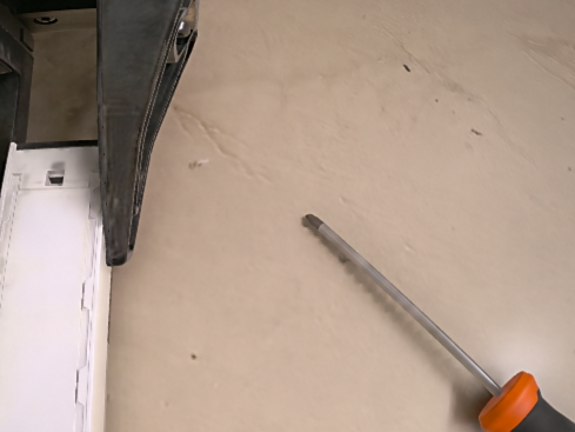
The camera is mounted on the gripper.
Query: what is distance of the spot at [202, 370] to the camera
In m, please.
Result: 0.143 m.
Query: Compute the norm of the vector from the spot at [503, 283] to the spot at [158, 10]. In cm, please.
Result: 12.6 cm.
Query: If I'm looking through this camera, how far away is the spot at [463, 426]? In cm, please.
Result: 14.6 cm.
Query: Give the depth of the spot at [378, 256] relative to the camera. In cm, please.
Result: 16.9 cm.
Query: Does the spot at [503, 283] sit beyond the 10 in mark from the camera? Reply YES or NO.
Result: NO.
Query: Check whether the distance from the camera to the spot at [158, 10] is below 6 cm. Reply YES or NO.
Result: NO.
